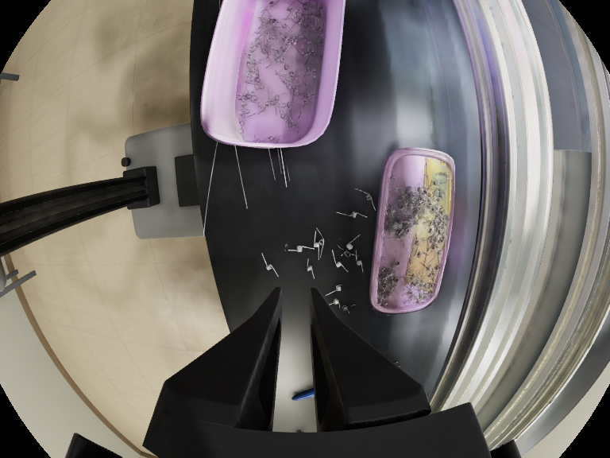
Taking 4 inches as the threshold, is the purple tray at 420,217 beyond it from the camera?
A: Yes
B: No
A
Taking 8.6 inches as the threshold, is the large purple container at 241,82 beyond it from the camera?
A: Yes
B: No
B
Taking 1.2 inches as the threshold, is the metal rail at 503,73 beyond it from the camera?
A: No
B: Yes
B
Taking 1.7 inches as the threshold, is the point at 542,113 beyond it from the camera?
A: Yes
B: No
A
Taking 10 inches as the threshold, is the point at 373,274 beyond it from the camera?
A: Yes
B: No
B
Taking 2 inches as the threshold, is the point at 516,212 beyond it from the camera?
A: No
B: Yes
B
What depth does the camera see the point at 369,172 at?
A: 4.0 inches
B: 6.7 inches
B
